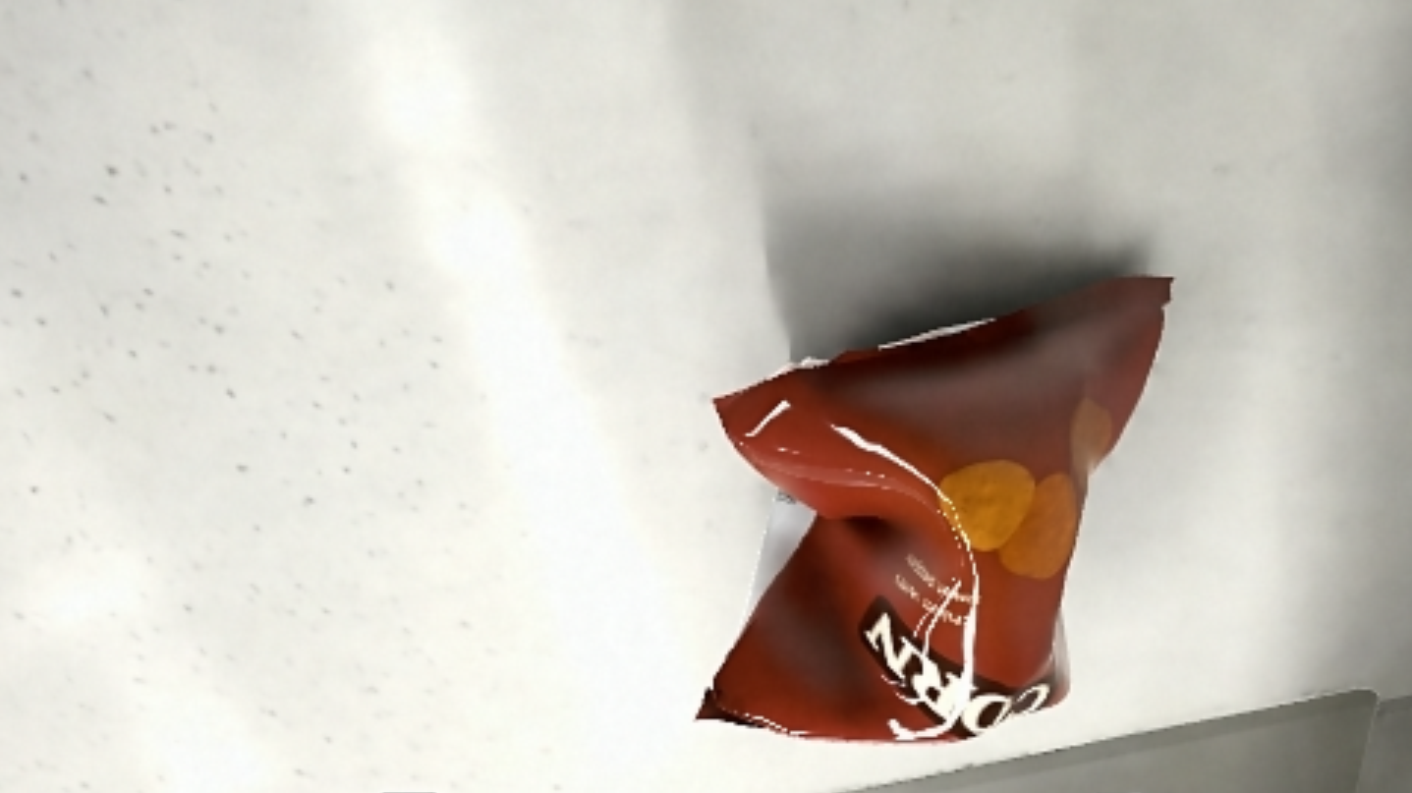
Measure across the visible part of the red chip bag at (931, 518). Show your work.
Actual span ≈ 10.8 cm
Edge pixels: (919, 742), (942, 330)
Span in pixels = √((942 − 919)² + (742 − 330)²) = 413 px
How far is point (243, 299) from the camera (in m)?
0.19
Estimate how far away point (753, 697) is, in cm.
18.5
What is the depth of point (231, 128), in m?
0.17
